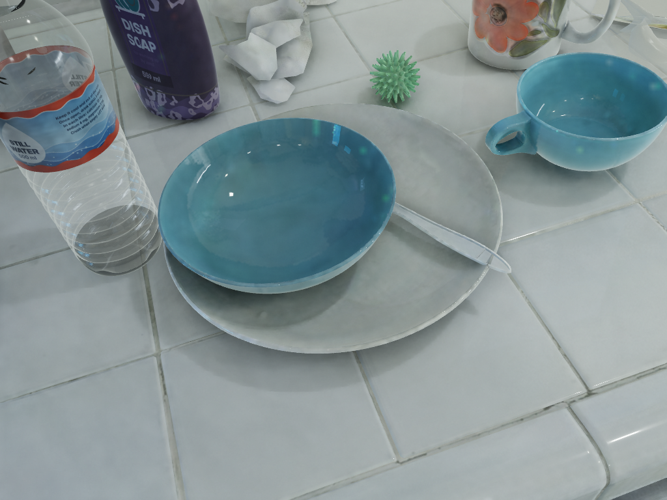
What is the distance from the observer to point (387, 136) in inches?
17.58

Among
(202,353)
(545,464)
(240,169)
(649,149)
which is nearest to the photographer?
(545,464)

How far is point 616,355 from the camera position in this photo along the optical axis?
338 mm

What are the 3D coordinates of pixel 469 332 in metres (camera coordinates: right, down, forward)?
(0.081, 0.049, 0.356)

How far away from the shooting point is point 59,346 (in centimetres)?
37.3

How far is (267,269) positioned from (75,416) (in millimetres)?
138

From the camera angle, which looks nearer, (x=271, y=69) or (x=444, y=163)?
(x=444, y=163)

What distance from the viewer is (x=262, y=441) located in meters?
0.322

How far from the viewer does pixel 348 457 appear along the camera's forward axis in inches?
12.32

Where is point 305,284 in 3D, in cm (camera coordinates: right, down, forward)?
(-1.5, 1.9, 32.7)

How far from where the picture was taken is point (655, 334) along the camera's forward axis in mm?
345

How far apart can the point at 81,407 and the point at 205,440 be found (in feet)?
0.259

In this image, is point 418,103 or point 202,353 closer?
point 202,353

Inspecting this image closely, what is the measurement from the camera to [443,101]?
1.649 feet

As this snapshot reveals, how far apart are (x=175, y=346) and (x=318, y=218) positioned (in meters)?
0.124

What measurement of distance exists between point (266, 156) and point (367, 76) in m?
0.165

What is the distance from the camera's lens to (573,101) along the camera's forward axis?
0.462m
